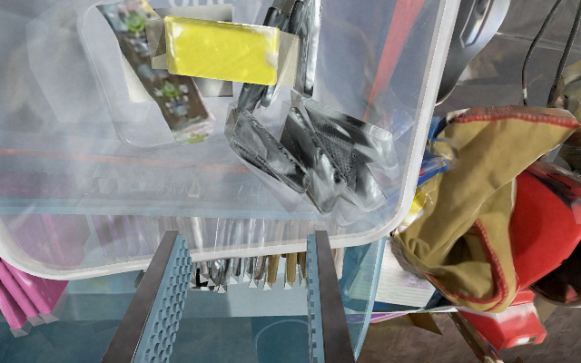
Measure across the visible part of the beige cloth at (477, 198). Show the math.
Physical size ≈ 20.1 cm
Endpoints: (442, 294), (512, 105)
Size in pixels = sqrt((512 - 442)^2 + (294 - 105)^2) = 202 px
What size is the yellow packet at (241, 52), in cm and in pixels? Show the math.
Physical size ≈ 9.2 cm
Endpoints: (148, 42), (297, 59)
Size in pixels = sqrt((297 - 148)^2 + (59 - 42)^2) = 150 px
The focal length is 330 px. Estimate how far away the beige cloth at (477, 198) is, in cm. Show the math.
Depth = focal length * physical size / size in pixels = 330 * 20.1 / 202 = 32.8 cm
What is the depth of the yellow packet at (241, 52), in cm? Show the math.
Depth = focal length * physical size / size in pixels = 330 * 9.2 / 150 = 20.2 cm
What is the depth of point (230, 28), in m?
0.189
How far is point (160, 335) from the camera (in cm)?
10.4
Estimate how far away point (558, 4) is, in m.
0.284
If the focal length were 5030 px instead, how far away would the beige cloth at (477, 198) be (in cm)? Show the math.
Depth = focal length * physical size / size in pixels = 5030 * 20.1 / 202 = 500.5 cm
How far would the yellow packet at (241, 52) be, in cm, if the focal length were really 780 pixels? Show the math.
Depth = focal length * physical size / size in pixels = 780 * 9.2 / 150 = 47.8 cm
